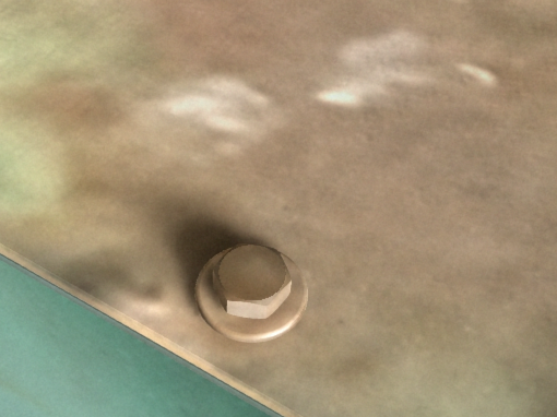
- width (the hex bolt at (249,274)): 16 millimeters
- camera depth of the hex bolt at (249,274): 246 millimeters
